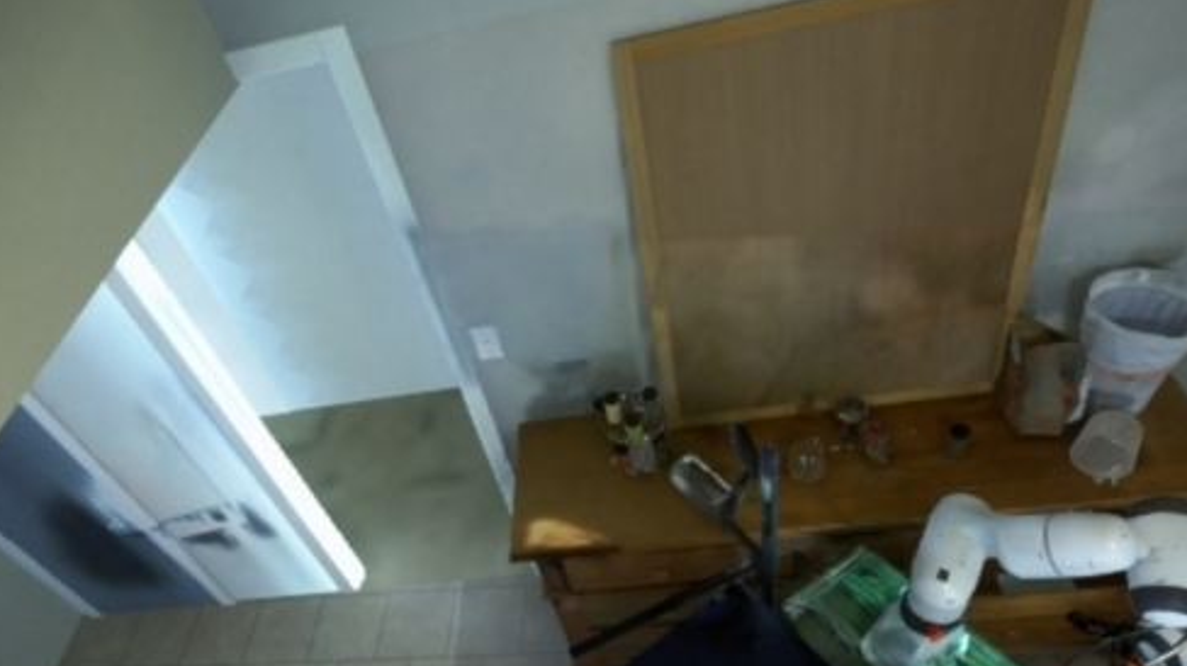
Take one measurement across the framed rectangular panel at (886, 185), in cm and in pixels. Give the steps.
Physical span ≈ 90.9 cm
Edges: (635, 223), (1055, 161)
Apparent span = √((1055 - 635)² + (223 - 161)²) = 425 px
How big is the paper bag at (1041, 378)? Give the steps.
Physical span ≈ 26.3 cm
Edges: (1028, 432), (1054, 328)
Apparent span = √((1054 - 1028)² + (432 - 328)²) = 107 px
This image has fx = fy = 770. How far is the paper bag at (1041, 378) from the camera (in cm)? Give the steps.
Depth = focal length · physical span / apparent span = 770 · 26.3 / 107 = 189.3 cm
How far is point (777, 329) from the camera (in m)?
1.994
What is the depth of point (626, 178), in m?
1.800
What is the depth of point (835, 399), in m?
2.134
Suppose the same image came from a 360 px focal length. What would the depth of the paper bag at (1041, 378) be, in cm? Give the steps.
Depth = focal length · physical span / apparent span = 360 · 26.3 / 107 = 88.5 cm
